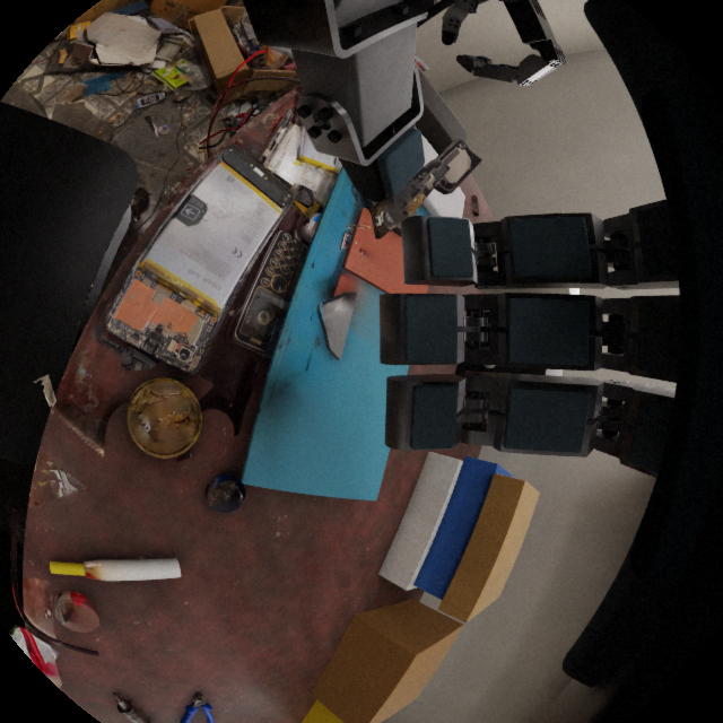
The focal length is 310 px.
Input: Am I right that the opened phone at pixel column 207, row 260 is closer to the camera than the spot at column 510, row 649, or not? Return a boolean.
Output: True
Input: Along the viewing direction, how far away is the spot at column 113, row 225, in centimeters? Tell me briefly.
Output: Somewhere near 35.7 cm.
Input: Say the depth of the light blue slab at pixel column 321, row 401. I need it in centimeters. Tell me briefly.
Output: Close to 22.8 cm.
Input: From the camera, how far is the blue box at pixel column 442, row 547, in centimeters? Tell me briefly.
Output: Depth: 33.1 cm.
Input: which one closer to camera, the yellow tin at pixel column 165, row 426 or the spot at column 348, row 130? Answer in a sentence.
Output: The spot at column 348, row 130 is closer to the camera.
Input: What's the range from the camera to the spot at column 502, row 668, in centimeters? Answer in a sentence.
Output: It's about 44.1 cm away.
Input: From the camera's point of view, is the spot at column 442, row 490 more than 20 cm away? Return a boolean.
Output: True
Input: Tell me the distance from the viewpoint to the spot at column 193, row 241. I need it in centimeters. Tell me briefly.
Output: 17.1 cm or so.
